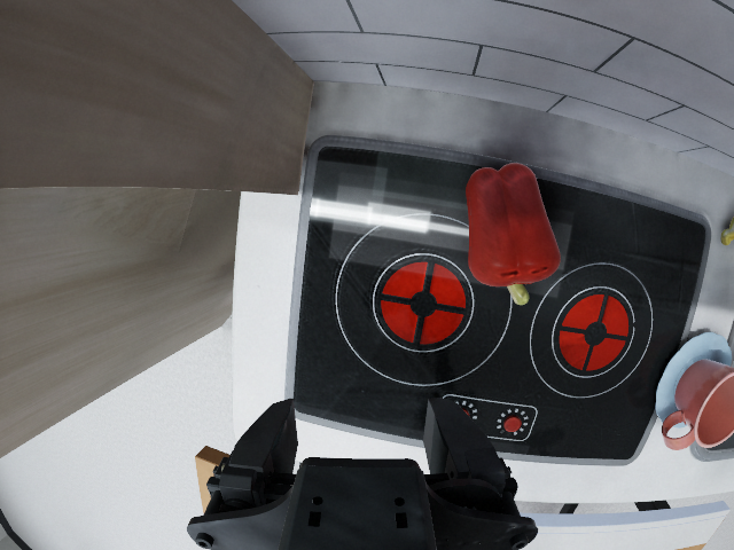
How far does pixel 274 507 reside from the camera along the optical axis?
0.255 feet

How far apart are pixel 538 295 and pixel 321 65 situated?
182mm

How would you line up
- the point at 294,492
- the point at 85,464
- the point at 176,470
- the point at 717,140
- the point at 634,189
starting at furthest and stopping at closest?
the point at 85,464 > the point at 176,470 > the point at 634,189 > the point at 717,140 > the point at 294,492

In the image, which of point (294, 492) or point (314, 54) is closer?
point (294, 492)

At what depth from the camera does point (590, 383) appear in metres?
0.21

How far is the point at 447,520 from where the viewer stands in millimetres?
78

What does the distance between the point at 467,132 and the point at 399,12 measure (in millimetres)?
103

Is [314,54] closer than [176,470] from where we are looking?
Yes

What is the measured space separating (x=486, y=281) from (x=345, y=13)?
134 mm

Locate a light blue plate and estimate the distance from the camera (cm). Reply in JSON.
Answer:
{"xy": [687, 354], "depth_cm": 18.6}

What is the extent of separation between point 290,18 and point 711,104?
18.3 centimetres

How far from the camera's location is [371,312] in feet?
0.74

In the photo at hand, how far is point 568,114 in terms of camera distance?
0.595ft

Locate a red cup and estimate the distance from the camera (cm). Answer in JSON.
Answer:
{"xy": [694, 402], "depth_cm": 16.3}

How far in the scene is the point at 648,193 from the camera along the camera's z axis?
7.28 inches

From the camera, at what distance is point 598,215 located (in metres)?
0.19

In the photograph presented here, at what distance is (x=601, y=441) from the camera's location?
0.700 ft

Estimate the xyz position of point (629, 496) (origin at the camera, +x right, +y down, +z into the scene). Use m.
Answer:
(0.223, 0.188, 0.220)

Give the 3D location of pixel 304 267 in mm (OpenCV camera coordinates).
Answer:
(-39, -5, 229)

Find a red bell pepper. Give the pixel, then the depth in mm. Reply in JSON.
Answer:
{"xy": [509, 195], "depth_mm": 165}
